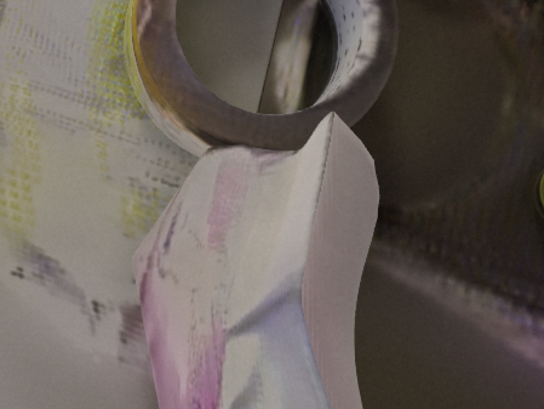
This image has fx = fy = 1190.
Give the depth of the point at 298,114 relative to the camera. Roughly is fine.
19 inches.

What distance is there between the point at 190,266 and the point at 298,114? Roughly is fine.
It's about 3 inches.

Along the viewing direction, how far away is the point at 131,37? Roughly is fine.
20 inches.

